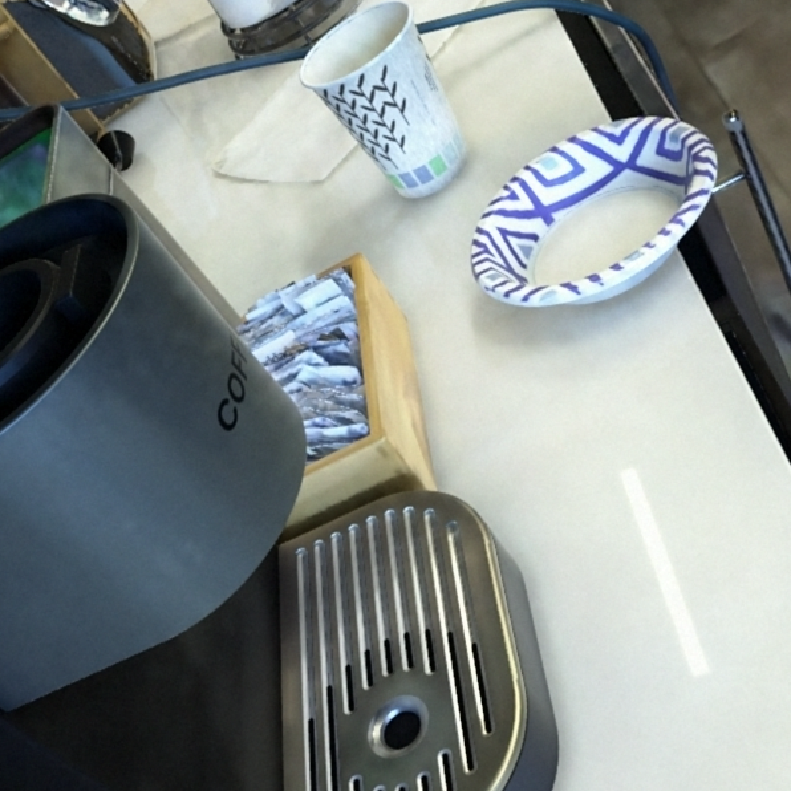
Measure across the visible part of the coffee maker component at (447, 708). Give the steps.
Physical size ≈ 12.7 cm
Endpoints: (282, 712), (553, 706)
Size in pixels = √((553 - 282)² + (712 - 706)²) = 271 px
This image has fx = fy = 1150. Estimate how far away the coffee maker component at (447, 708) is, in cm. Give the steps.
Distance = focal length · physical size / size in pixels = 1150 · 12.7 / 271 = 53.9 cm
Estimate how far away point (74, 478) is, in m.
0.311
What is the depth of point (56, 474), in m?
0.308
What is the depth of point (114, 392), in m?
0.309
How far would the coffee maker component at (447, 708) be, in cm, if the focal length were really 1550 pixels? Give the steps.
Distance = focal length · physical size / size in pixels = 1550 · 12.7 / 271 = 72.6 cm
